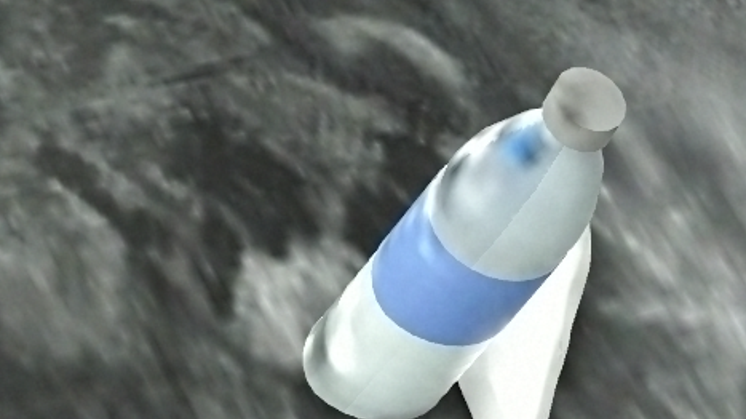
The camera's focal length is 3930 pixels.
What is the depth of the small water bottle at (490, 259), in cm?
157.2
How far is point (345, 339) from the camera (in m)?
1.612
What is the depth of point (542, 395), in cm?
164.8
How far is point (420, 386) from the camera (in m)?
1.617
